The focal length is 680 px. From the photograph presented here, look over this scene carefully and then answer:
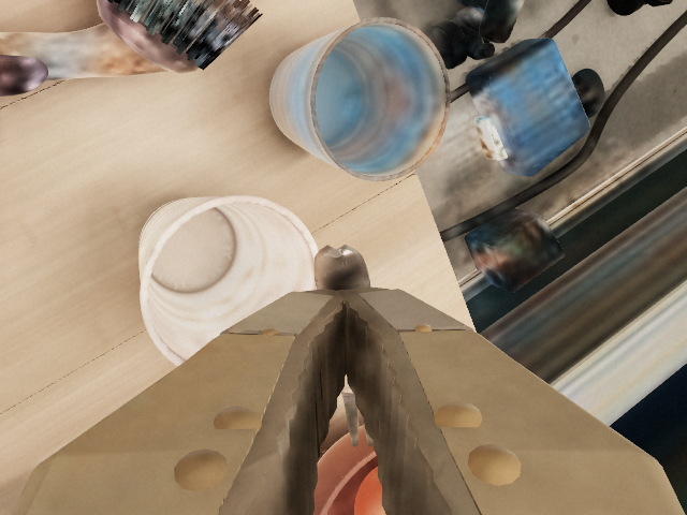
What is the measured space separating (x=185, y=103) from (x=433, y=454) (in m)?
0.342

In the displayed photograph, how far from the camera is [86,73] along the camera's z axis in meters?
0.342

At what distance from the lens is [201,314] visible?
38.4 cm

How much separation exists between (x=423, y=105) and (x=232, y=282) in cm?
15.2

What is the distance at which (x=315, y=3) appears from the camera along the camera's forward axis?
0.415m

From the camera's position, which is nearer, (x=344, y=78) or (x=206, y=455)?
(x=206, y=455)

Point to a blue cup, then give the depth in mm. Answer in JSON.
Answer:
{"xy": [350, 112], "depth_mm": 437}

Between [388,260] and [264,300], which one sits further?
[388,260]

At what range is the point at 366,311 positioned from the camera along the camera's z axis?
0.141m

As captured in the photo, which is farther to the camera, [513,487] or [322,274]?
[322,274]

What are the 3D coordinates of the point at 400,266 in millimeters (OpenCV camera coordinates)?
(41, 7, 485)

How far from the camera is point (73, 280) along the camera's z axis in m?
0.389

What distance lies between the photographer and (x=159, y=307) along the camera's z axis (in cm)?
36.1

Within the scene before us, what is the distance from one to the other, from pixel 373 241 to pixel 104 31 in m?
0.218

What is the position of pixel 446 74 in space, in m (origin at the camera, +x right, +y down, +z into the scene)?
(0.054, -0.097, 0.361)

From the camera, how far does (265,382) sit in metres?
0.109

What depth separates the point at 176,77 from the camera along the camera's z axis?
38.9cm
